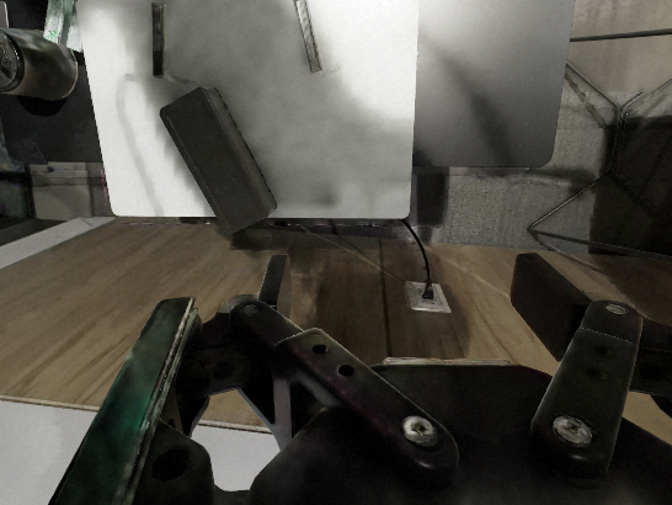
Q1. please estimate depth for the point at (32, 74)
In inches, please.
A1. Approximately 14.2 inches.

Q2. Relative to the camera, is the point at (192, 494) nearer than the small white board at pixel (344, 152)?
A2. Yes.

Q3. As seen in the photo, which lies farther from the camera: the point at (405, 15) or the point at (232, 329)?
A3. The point at (405, 15).

